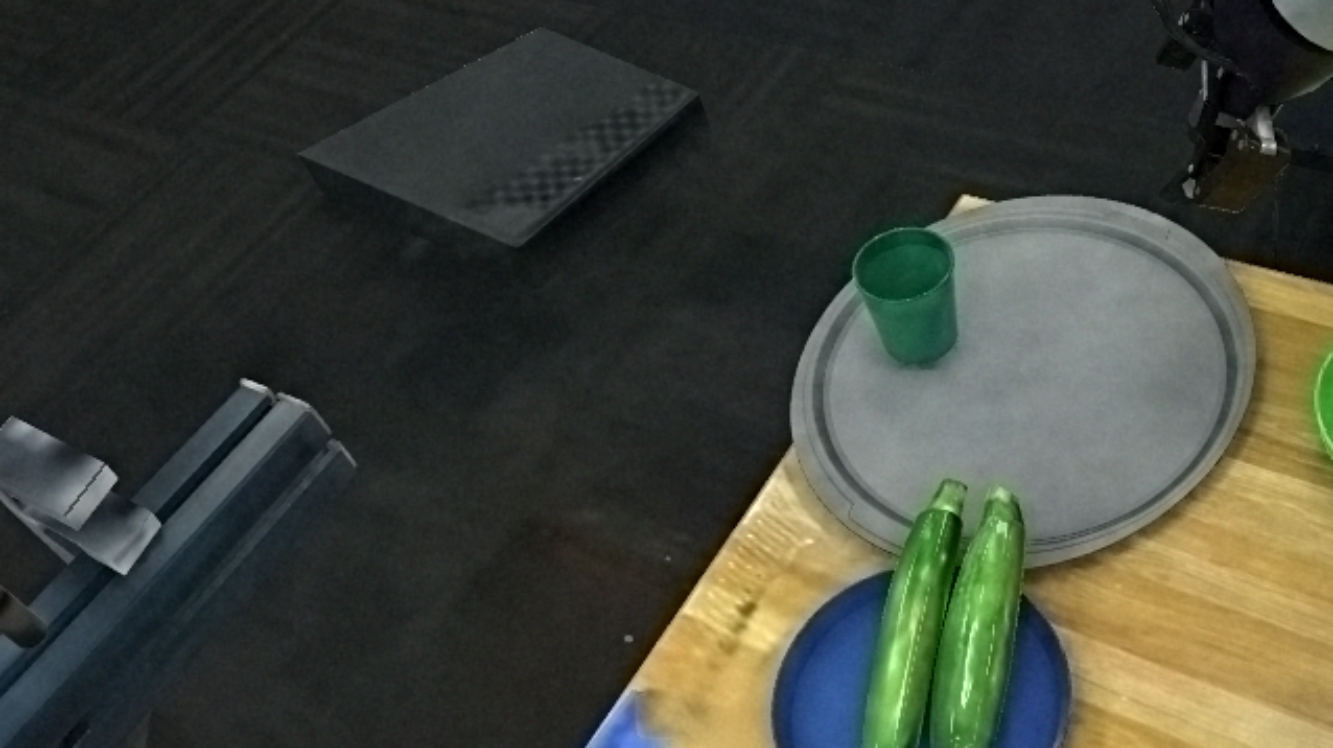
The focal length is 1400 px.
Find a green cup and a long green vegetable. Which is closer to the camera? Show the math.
Green cup: at (899, 262), depth: about 105.6 cm
Long green vegetable: at (964, 640), depth: about 83.2 cm
Comparison: 83.2 < 105.6
Answer: long green vegetable
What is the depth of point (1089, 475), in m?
0.96
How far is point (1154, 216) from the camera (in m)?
1.10
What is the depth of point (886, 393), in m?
1.04
